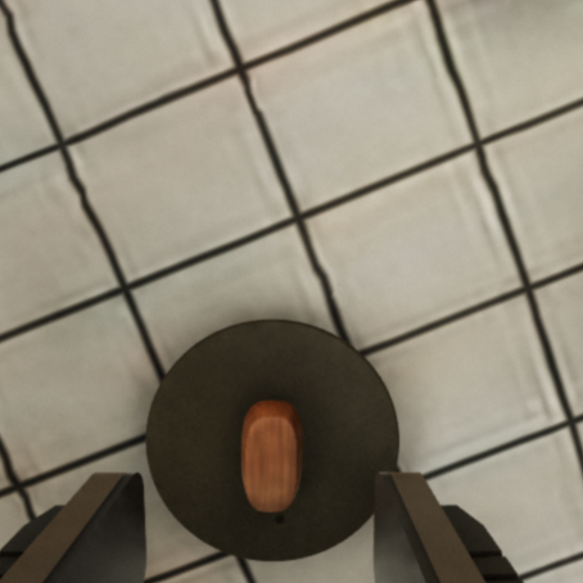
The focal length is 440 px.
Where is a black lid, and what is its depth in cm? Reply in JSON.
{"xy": [254, 462], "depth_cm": 9.5}
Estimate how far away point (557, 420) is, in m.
0.116
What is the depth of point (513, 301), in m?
0.112
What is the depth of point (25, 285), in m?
0.112
